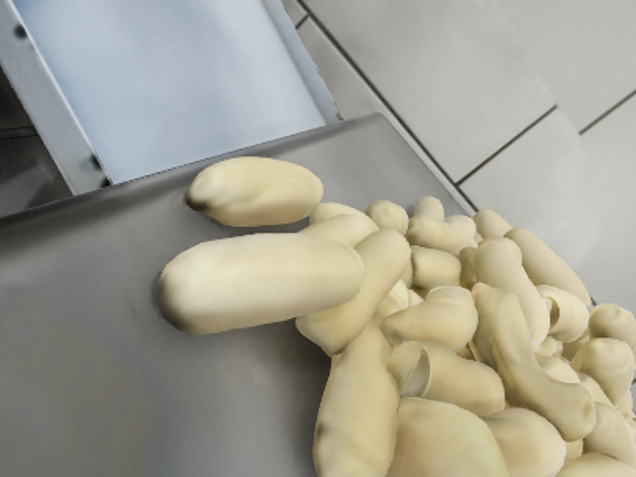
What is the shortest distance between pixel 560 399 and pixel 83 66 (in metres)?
0.288

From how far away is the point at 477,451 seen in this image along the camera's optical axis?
0.573 feet

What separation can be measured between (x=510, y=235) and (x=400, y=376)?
8.58 inches

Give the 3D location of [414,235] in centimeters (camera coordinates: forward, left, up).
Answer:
(34.4, -6.7, 0.2)

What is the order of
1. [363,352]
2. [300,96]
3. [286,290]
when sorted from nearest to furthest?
[286,290], [363,352], [300,96]

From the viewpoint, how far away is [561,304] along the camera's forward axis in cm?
30.2

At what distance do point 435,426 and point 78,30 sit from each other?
26.5cm

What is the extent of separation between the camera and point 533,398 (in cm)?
23.5

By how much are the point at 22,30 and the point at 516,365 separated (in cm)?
27.0

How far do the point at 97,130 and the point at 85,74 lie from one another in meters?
0.033

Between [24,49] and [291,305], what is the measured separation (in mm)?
162

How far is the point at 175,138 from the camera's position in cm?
31.2

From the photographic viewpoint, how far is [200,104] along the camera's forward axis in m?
0.349

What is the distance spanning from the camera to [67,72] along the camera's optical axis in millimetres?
259

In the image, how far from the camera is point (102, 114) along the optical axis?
268 mm

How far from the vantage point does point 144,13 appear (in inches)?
13.16

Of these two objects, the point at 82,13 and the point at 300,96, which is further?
the point at 300,96

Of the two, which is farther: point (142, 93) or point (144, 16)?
point (144, 16)

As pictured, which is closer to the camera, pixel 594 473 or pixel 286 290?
pixel 286 290

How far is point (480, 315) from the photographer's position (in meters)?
0.267

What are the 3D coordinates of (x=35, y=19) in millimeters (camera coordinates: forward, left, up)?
(253, 138, 108)

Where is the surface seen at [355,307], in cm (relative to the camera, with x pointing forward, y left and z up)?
(22.7, -1.7, -3.0)

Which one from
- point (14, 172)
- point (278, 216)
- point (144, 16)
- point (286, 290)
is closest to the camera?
point (286, 290)
